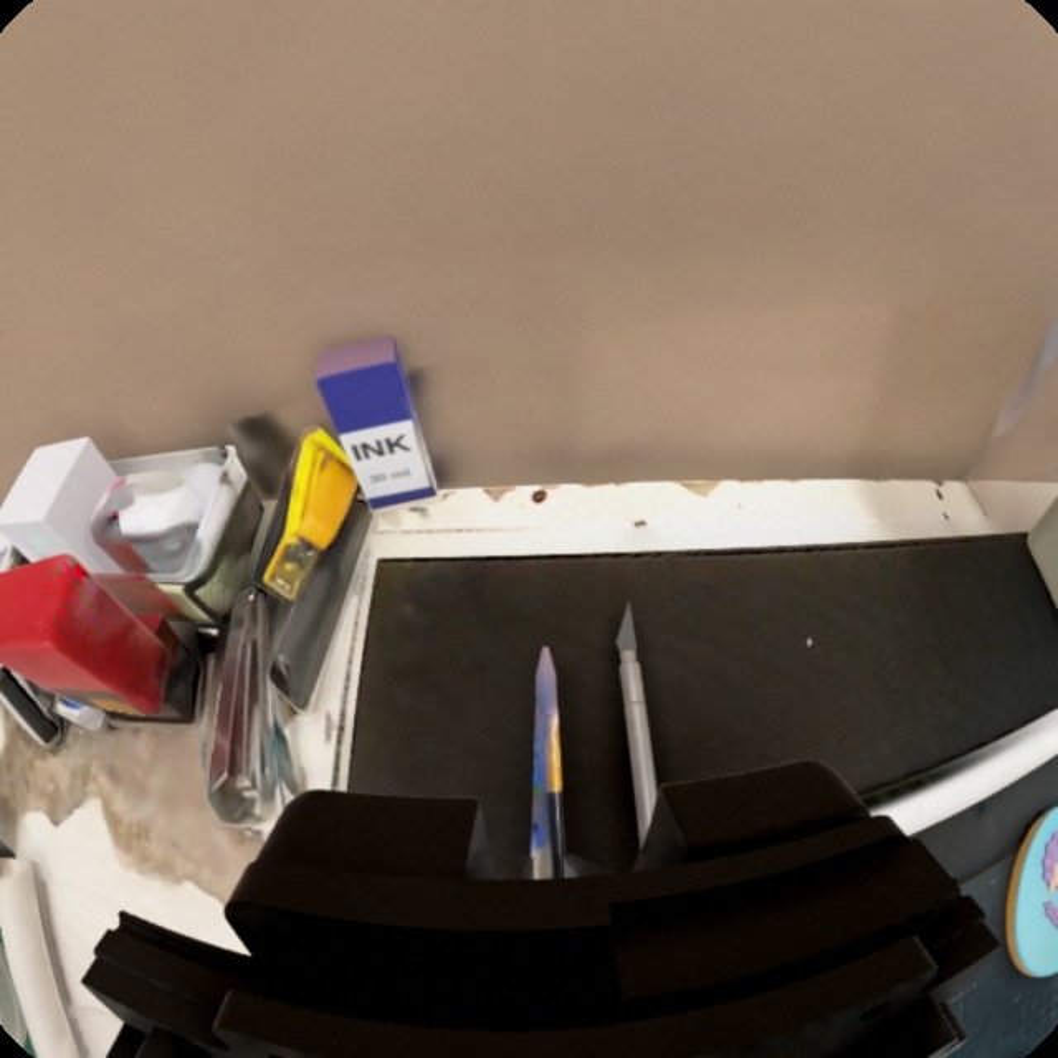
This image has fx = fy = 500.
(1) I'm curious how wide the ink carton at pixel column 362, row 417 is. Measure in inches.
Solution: 1.6 in
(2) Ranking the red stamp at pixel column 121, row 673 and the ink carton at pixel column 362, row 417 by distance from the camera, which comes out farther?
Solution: the ink carton
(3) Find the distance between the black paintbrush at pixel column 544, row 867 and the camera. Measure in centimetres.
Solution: 12.4 cm
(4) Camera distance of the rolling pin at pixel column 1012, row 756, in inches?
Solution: 5.4 in
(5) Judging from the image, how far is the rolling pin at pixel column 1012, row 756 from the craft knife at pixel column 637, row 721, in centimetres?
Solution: 19.2 cm
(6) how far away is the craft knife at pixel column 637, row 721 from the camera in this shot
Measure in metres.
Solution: 0.180 m
